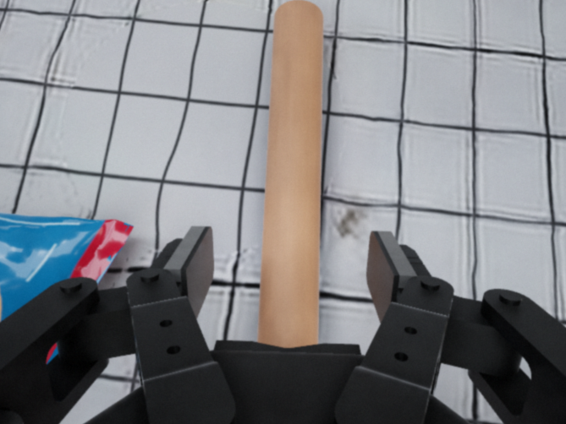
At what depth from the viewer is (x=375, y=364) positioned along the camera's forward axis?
7.4cm

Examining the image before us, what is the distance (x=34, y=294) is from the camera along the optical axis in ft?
0.562

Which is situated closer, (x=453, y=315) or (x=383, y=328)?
(x=383, y=328)

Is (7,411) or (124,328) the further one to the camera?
(124,328)

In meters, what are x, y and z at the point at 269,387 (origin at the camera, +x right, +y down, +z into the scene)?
(-0.002, 0.032, 0.077)

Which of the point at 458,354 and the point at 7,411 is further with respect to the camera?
the point at 458,354

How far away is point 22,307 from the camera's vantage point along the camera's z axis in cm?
9.8

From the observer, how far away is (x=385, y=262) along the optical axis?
5.09 inches

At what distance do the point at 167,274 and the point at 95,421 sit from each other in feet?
0.161

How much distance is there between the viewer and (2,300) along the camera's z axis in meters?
0.165

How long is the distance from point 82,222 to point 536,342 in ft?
0.565

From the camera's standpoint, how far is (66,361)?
108 mm

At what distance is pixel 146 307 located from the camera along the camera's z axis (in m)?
0.090

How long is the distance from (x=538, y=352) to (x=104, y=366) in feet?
0.346

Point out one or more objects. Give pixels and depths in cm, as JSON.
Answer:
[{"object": "wooden stick", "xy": [282, 250], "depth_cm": 17.8}]

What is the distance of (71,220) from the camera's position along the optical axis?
7.21 inches

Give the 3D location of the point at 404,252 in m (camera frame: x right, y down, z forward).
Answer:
(0.042, 0.014, 0.143)

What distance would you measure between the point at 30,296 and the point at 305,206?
0.390ft
